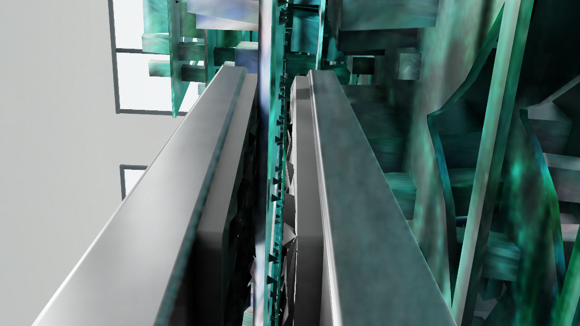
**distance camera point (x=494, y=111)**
78mm.

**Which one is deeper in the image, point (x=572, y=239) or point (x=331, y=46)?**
Point (x=331, y=46).

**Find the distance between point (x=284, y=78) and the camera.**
182mm.

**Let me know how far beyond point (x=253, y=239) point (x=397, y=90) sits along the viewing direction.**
62mm.

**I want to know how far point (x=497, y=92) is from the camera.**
78mm.

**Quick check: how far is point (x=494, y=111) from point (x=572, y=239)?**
47mm.

